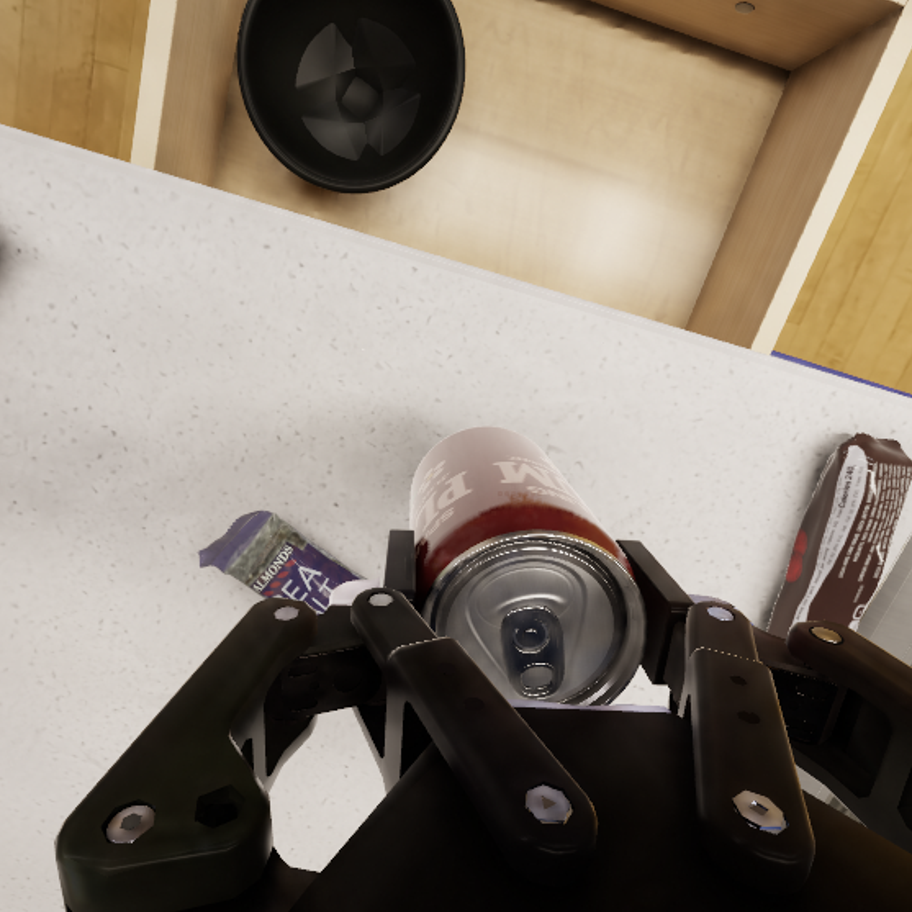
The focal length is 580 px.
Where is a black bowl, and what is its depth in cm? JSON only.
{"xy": [338, 5], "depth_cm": 33.4}
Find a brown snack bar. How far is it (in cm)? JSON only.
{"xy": [830, 555], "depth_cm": 27.4}
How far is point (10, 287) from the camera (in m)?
0.260
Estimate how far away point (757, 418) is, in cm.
27.8
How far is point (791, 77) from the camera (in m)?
0.366
